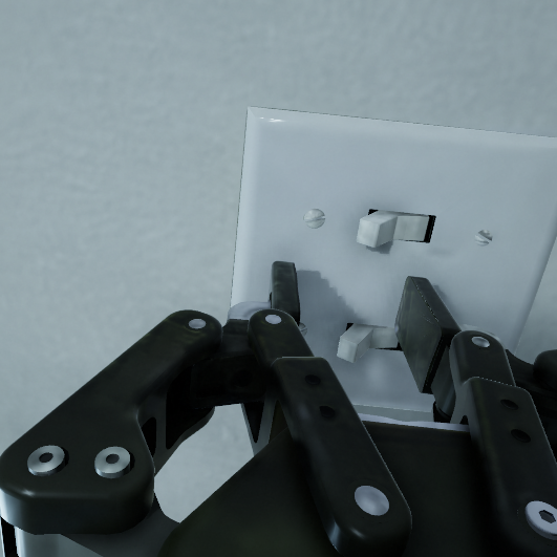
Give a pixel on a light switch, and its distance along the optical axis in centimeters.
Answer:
(362, 334), 18.6 centimeters

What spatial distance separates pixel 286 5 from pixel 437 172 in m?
0.073

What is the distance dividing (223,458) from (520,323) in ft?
0.450

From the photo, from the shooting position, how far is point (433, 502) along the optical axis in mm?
81

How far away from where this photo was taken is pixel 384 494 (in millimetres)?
73

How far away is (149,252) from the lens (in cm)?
18.4

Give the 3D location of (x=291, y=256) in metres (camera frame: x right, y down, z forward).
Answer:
(0.004, -0.008, 0.180)

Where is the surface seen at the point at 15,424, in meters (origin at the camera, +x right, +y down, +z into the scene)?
(-0.117, 0.065, 0.218)

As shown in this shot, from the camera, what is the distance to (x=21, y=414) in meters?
0.215

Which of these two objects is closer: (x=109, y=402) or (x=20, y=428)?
(x=109, y=402)

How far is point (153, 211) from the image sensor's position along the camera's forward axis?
0.177 metres

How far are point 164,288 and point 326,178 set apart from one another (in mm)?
75

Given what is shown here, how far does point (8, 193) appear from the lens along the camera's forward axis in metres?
0.174

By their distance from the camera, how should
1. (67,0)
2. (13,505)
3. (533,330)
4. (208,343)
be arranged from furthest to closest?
(533,330) > (67,0) > (208,343) > (13,505)

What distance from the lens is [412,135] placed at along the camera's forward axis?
0.163 metres

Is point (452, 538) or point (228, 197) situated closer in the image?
point (452, 538)

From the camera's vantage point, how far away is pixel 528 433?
0.296ft

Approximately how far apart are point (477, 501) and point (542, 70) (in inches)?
5.43
